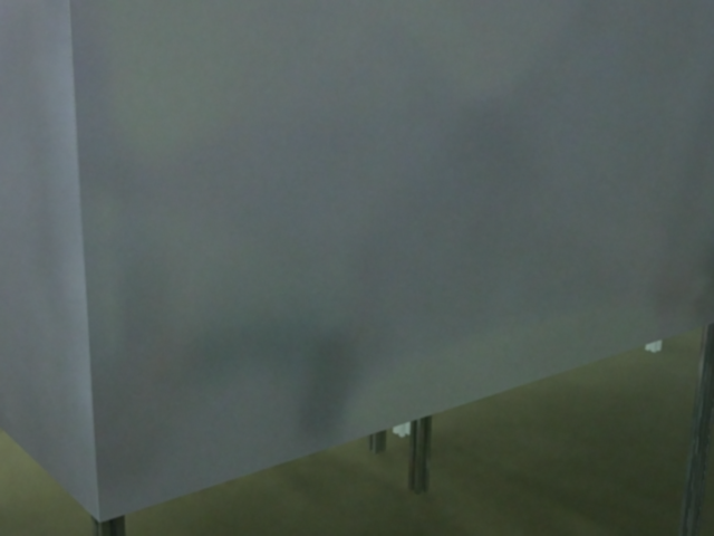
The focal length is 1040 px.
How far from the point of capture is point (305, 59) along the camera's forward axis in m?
1.216

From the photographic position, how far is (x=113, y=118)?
3.556 ft

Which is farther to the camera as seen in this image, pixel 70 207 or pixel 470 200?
pixel 470 200

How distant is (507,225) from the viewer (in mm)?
1500

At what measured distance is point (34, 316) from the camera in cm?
124.8

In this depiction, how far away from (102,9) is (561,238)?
0.810 metres

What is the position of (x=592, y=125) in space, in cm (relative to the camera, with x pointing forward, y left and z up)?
(156.7, -35.6, 21.4)

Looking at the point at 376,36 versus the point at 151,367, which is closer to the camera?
the point at 151,367

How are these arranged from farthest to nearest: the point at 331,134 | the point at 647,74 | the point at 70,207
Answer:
the point at 647,74, the point at 331,134, the point at 70,207

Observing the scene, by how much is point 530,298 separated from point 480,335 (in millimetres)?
110

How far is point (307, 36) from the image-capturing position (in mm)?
1210

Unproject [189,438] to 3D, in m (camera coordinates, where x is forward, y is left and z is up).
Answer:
(1.238, 0.200, -0.202)

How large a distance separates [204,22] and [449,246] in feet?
1.598

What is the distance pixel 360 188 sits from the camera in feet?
4.310

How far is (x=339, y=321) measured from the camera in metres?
1.343

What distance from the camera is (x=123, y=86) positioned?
1082mm

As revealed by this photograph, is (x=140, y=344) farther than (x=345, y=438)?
No

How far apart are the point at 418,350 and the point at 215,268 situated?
365mm

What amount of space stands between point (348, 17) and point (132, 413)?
528mm

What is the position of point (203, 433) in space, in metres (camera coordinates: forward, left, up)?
(1.249, 0.184, -0.199)

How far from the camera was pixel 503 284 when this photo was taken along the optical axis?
1.525 m

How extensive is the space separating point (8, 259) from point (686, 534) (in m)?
1.439

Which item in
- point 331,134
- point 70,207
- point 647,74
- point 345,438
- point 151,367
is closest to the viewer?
point 70,207
